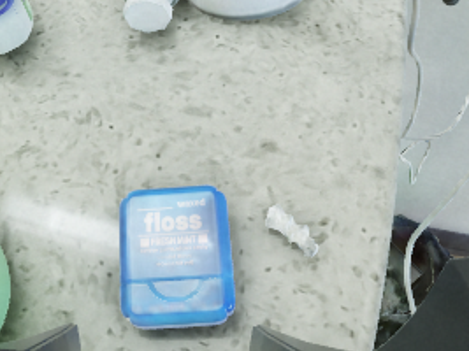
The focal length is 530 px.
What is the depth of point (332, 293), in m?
0.189
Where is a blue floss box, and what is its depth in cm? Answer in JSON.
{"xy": [181, 269], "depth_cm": 18.2}
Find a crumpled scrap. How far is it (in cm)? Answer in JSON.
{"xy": [287, 223], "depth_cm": 19.7}
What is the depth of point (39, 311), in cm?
19.1
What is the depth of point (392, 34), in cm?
25.0
